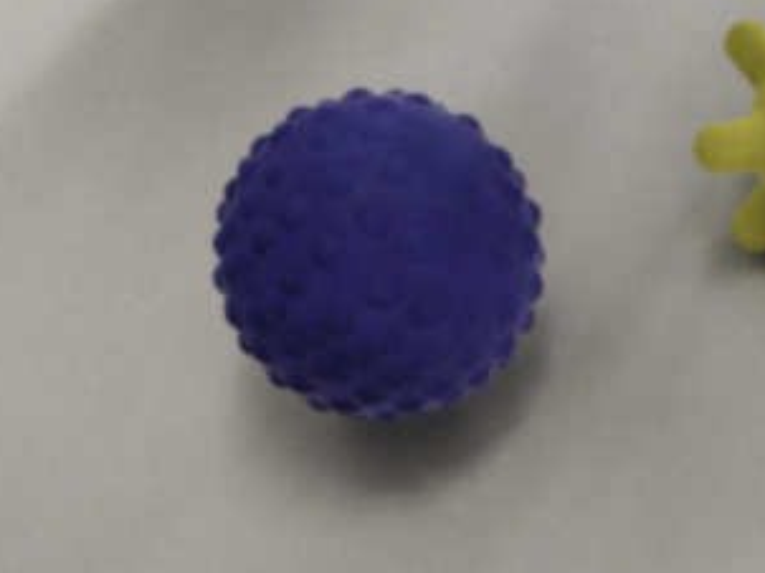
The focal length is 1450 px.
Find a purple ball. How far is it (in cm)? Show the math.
Position in the image: (398, 188)
Endpoints: (378, 94), (378, 420)
Span in pixels = 420 - 94 = 326 px
True span ≈ 8.0 cm
Distance from the camera = focal length * true span / span in pixels = 1450 * 8.0 / 326 = 35.6 cm
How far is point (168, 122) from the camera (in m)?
0.506
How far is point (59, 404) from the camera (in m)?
0.432
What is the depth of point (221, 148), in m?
0.489
